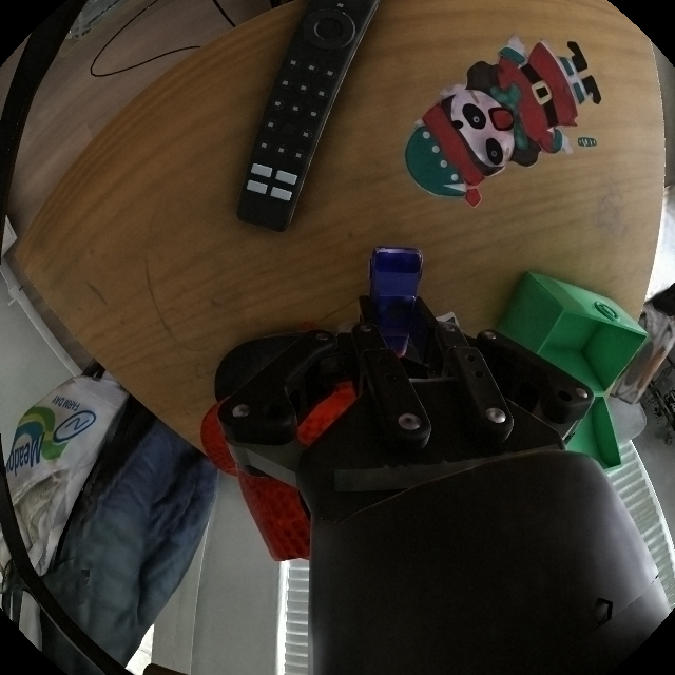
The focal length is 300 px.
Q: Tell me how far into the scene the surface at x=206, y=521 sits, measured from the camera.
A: 44.9 centimetres
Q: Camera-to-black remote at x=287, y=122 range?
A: 12.1 centimetres
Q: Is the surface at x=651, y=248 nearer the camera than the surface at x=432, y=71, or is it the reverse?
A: the surface at x=432, y=71
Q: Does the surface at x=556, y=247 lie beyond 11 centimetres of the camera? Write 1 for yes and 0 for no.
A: 1
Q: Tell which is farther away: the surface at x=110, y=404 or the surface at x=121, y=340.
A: the surface at x=110, y=404
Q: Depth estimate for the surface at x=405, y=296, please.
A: 14.5 centimetres
